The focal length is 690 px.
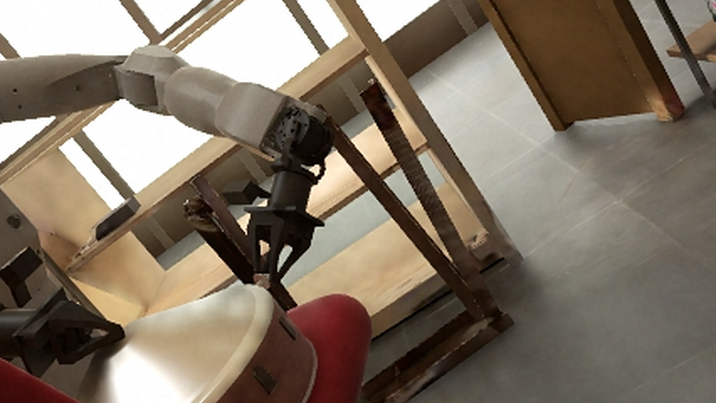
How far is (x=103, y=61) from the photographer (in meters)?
1.271

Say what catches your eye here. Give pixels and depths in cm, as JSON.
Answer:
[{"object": "dark brown frame stand", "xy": [410, 382], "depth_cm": 141.5}]

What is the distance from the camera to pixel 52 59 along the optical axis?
1.244m

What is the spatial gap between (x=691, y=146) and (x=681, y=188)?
16.8 cm

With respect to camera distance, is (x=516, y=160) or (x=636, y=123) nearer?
(x=636, y=123)

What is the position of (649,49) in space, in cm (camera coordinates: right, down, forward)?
(68.1, -35.3, 174.2)

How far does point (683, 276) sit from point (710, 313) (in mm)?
124

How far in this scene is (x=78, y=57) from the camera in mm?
1261

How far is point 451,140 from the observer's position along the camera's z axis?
8.855 ft

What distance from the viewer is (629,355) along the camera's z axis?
1.178m

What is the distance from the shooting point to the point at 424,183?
1.272 meters

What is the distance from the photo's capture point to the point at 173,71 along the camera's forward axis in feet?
3.919

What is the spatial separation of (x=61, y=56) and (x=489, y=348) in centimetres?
100.8

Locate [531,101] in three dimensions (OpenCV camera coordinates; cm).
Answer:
(59.9, -34.2, 251.8)

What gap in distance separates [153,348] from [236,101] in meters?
0.462

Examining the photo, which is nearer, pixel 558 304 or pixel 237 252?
pixel 237 252

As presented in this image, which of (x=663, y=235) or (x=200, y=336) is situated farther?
(x=663, y=235)

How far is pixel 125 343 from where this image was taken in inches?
28.91
